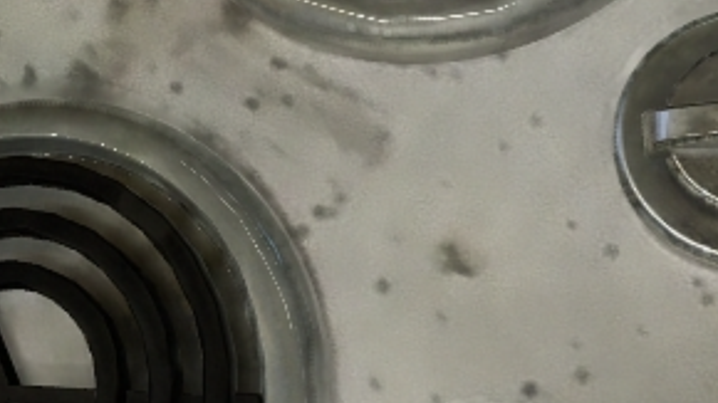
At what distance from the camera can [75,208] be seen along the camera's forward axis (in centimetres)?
33.2

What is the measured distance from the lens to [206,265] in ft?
1.058

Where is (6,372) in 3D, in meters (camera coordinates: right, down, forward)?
(-0.075, 0.037, 0.322)

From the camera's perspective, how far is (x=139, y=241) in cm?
32.7

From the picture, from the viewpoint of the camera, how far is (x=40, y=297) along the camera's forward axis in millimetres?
330

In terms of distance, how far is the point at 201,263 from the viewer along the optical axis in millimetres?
315

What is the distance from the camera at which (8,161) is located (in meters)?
0.326

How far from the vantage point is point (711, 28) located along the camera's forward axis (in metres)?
0.311

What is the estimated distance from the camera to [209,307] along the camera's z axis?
1.012 feet

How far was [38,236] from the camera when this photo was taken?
32.2 centimetres

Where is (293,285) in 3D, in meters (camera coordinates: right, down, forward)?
(-0.014, 0.017, 0.315)
